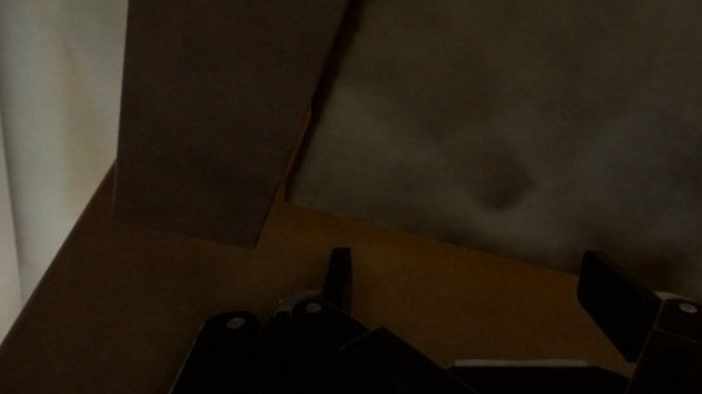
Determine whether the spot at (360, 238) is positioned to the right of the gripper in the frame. nope
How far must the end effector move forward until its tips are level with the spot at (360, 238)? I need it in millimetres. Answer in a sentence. The forward offset of the spot at (360, 238) from the gripper's fingertips along the tool axis is 20 mm.
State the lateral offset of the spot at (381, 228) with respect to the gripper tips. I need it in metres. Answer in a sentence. To line the gripper up with the spot at (381, 228), it needs to move 0.032 m left.
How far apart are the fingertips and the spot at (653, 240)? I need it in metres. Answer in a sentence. The spot at (653, 240) lies roughly 0.094 m from the fingertips.
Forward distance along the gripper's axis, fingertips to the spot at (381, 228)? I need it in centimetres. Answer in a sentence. Counting only the direction the gripper points, the spot at (381, 228) is ahead of the jaw tips by 3.2 cm.
